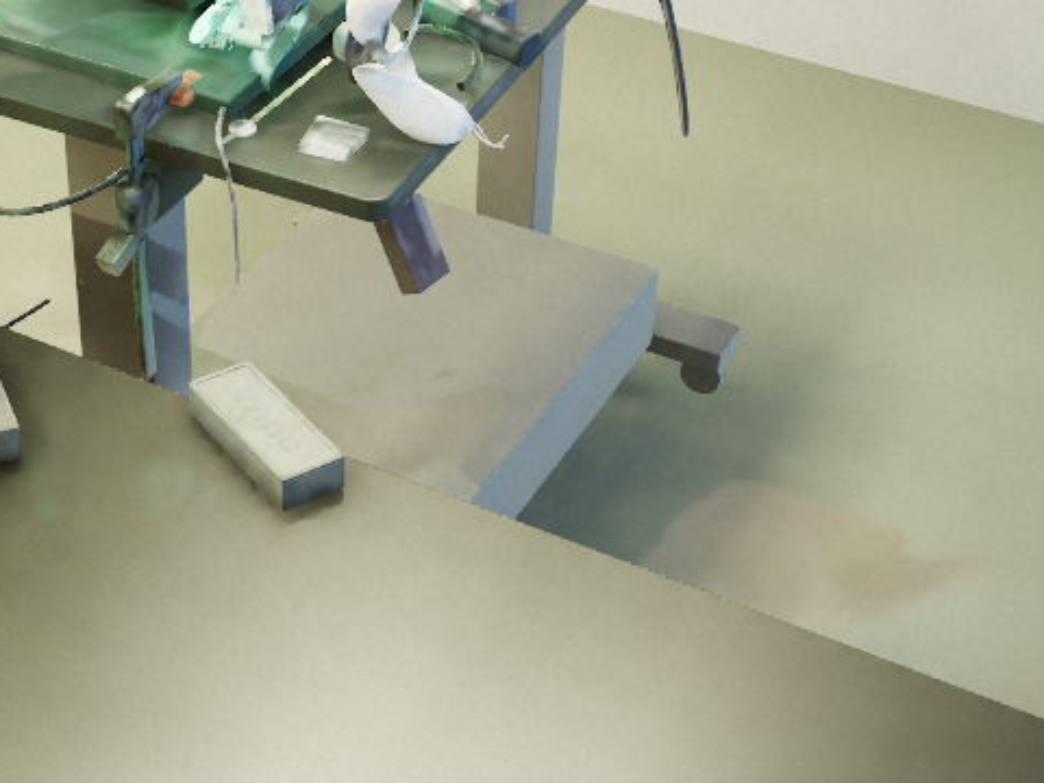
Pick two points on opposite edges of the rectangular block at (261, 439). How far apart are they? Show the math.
Real span: about 5.5 cm
Edges: (238, 463), (294, 406)
Span in the image = sqrt((294 - 238)^2 + (463 - 406)^2) = 80 px
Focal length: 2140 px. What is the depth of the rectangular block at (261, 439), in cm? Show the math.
Distance = focal length * real span / span in the image = 2140 * 5.5 / 80 = 147.1 cm
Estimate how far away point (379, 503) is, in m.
1.415
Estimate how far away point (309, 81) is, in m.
1.655
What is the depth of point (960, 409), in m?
2.694
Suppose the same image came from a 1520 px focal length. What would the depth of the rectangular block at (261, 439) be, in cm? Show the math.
Distance = focal length * real span / span in the image = 1520 * 5.5 / 80 = 104.5 cm
